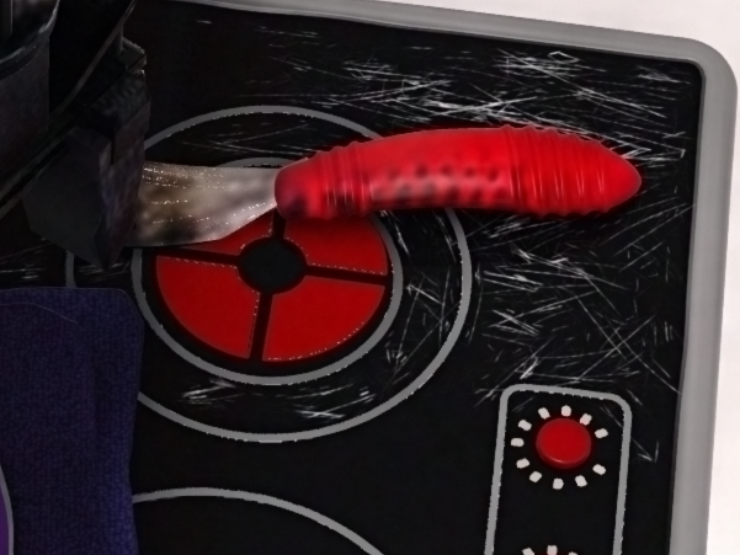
the depth at the spot at pixel [121, 513] (centimeters)? No need to be exact.
approximately 89 centimeters
i need the depth for the spot at pixel [603, 148]
Measure in centimeters. No need to be exact.
approximately 94 centimeters
Please report the distance between the lens and the spot at pixel [138, 479]. Measure in centimeters. No need to be exact.
approximately 90 centimeters
